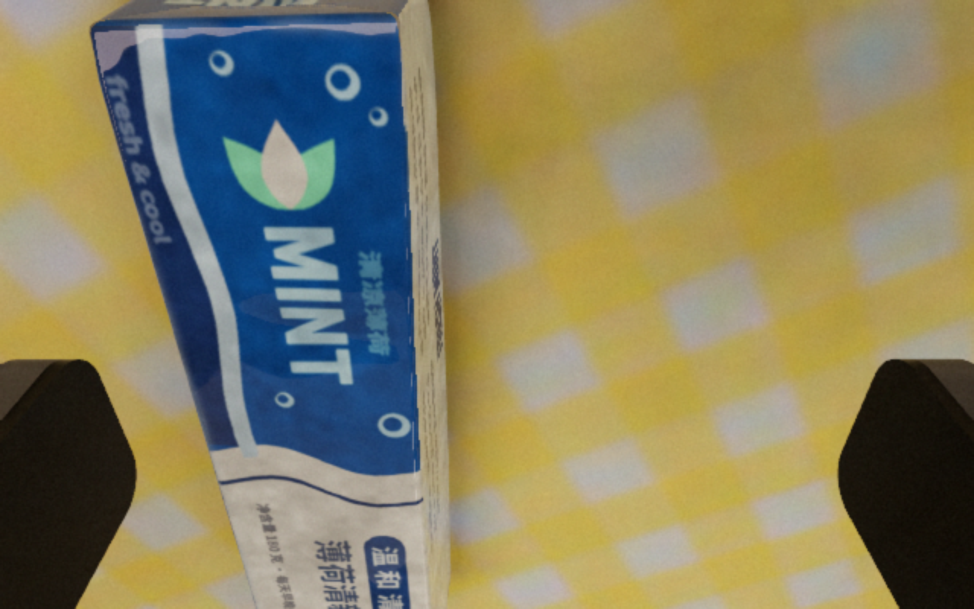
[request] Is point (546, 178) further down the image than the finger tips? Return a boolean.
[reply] false
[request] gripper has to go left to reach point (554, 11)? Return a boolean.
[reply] false
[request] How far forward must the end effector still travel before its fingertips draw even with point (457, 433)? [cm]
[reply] roughly 10.3 centimetres
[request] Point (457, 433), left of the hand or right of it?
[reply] left
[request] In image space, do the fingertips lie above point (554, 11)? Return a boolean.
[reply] false
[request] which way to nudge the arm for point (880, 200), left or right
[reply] right
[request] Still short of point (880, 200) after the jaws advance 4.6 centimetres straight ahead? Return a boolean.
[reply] true
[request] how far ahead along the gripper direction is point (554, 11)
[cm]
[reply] roughly 10.3 centimetres
